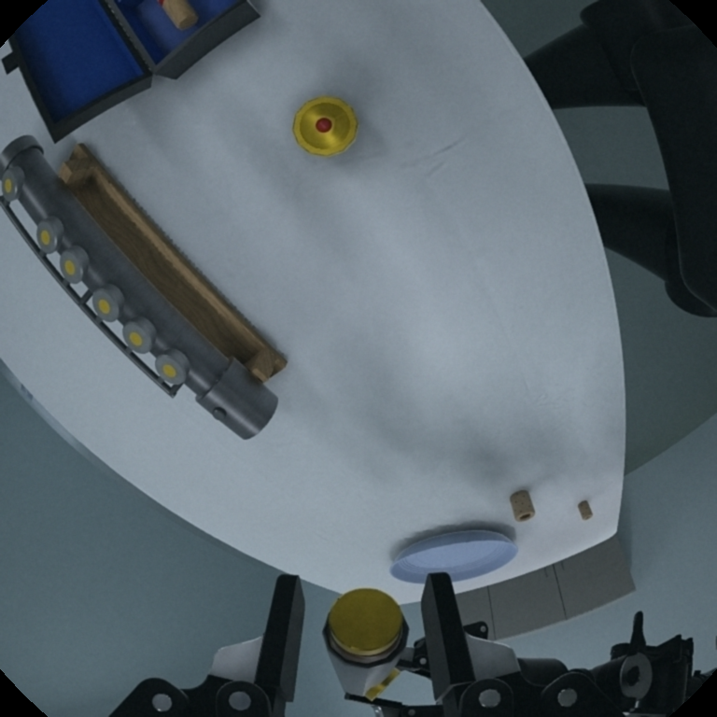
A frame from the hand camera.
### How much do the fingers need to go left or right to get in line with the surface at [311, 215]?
Left: 2.9 cm.

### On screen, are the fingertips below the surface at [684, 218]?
Yes.

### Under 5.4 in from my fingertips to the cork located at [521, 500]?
No.

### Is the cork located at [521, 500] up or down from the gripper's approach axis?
Down.

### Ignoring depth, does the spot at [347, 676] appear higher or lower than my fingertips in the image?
Lower.

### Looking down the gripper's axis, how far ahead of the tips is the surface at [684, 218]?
13.8 cm.

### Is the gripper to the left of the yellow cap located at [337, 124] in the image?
No.

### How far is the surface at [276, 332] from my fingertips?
17.2 cm.

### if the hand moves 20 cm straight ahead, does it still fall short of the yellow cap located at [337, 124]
No.

